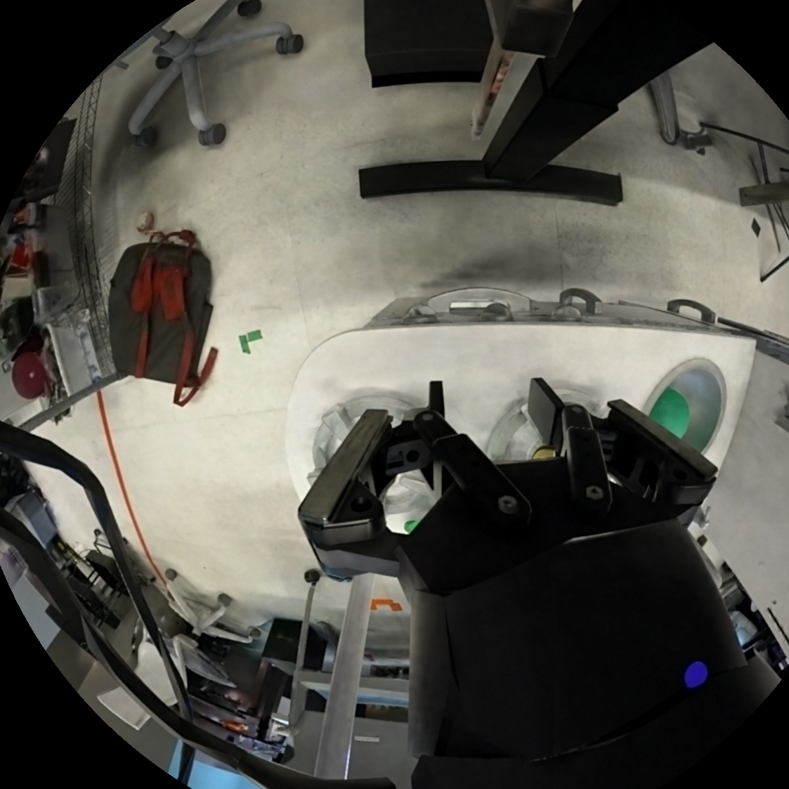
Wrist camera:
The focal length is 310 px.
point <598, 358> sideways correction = 0.13 meters to the right.
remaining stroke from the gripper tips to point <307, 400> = 0.09 meters.
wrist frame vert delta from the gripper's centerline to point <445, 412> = 0.06 meters down.
